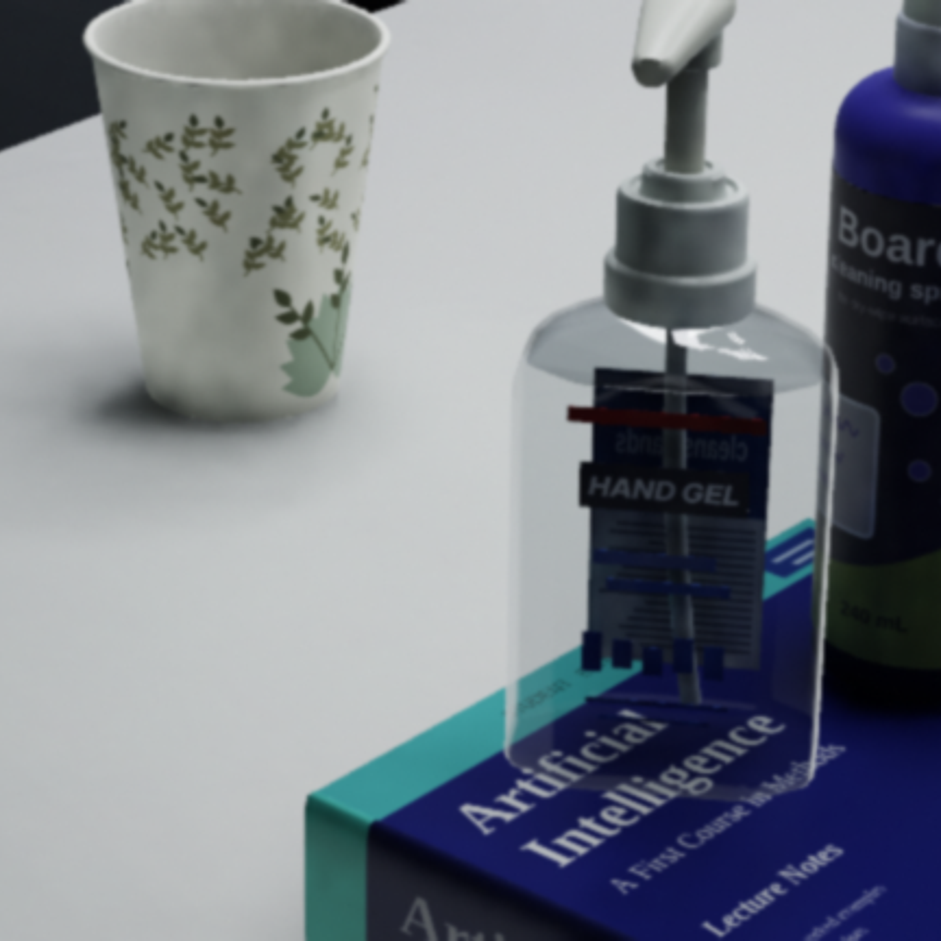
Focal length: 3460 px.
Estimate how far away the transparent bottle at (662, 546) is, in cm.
72.4
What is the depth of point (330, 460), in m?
0.997
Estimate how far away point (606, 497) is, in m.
0.714
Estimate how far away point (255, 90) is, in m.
0.961
